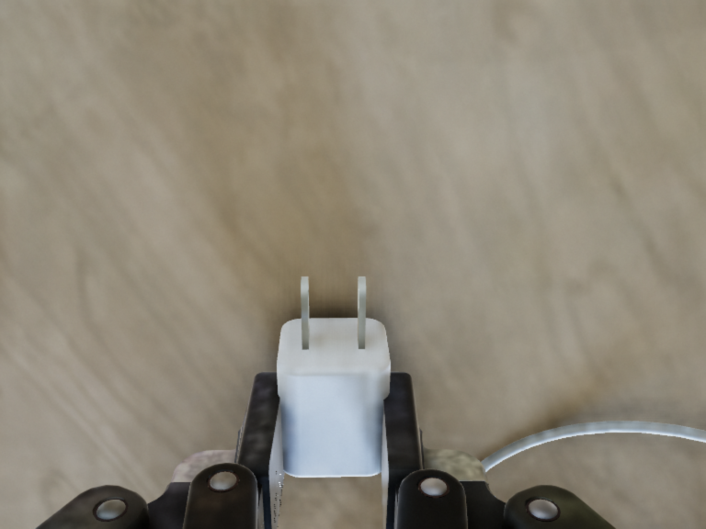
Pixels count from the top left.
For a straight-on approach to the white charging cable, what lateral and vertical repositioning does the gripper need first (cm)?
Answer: 5.4 centimeters to the right, then 1.7 centimeters down
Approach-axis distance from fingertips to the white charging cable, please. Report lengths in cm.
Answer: 1.1 centimeters
